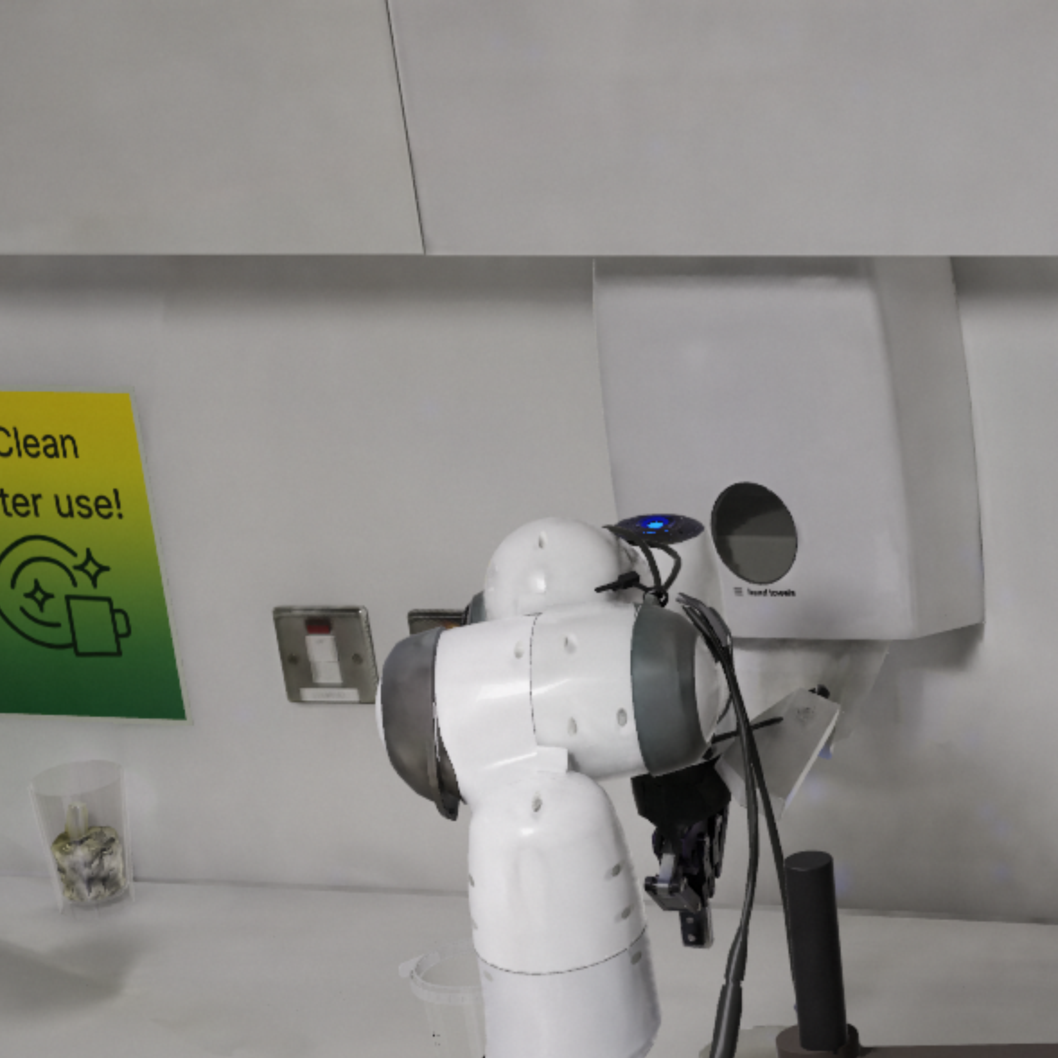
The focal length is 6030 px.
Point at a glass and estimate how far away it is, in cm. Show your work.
Position in the image: (94, 864)
Edge pixels: (75, 761), (90, 919)
Size in pixels = sqrt((90 - 75)^2 + (919 - 761)^2) = 159 px
Physical size: about 13.5 cm
Distance from the camera = focal length * physical size / size in pixels = 6030 * 13.5 / 159 = 512.0 cm
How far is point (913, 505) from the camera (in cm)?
455.0
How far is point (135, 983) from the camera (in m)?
4.887
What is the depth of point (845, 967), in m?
4.728
